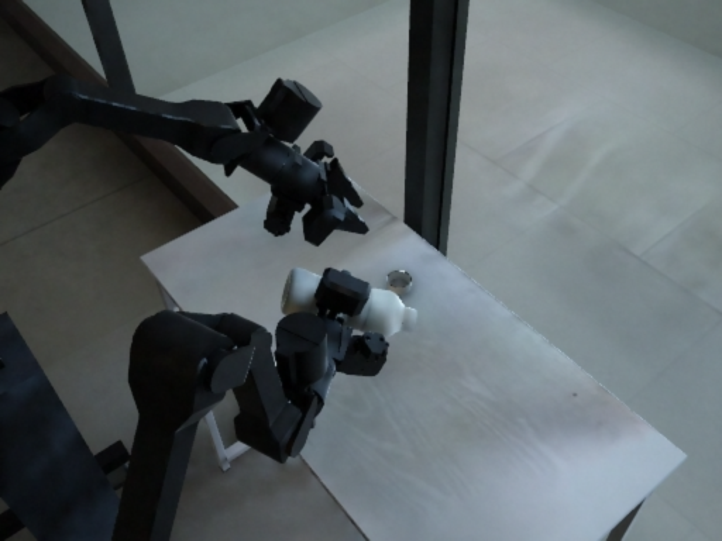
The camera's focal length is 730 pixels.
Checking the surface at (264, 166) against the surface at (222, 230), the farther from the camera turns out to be the surface at (222, 230).
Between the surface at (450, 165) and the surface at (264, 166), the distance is 15.4 inches.
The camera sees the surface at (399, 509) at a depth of 36.1 inches.
